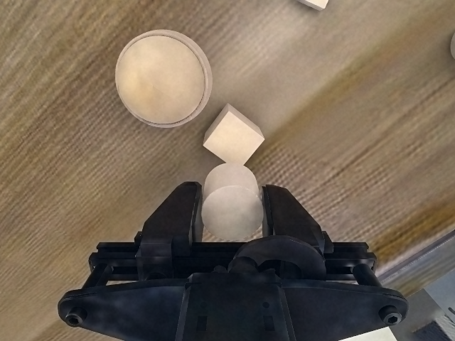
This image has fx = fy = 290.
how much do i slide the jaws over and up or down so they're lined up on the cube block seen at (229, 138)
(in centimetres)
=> 0.1 left, 2.0 up
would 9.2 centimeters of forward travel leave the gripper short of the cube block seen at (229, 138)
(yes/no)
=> no
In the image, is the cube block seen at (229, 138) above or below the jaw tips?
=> above
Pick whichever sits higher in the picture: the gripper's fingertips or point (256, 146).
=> point (256, 146)
